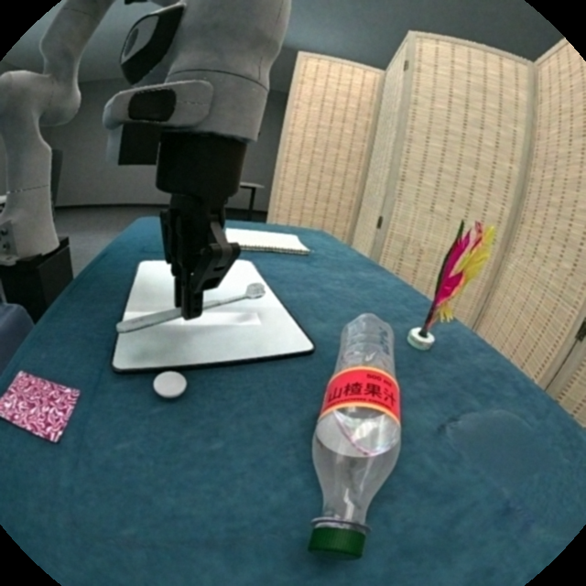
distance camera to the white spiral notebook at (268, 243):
25.7 inches
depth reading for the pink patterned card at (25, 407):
4.7 inches
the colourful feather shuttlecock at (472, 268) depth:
10.7 inches
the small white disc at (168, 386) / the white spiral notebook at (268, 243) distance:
20.0 inches
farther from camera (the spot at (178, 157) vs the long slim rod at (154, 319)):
the long slim rod at (154, 319)
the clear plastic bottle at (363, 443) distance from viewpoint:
5.0 inches
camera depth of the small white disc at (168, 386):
7.5 inches
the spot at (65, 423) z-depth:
5.1 inches
